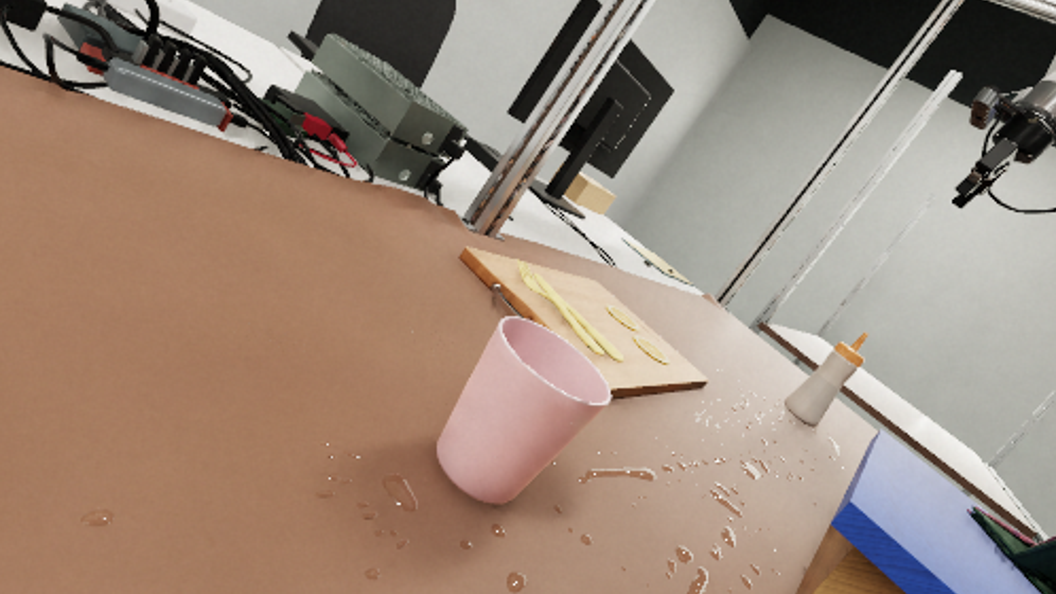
Query: I'm about to grab the pink cup. How wide is it? [inches]
Result: About 2.6 in
Query: how long is the thing, the pink cup
[inches]
Result: About 4.1 in
Query: Depth of the pink cup from the viewer? [inches]
Result: About 12.1 in
Query: Taking depth into account, what's the distance between the sauce bottle @ 813,408 and the pink cup @ 524,425? [inches]
Result: About 35.8 in
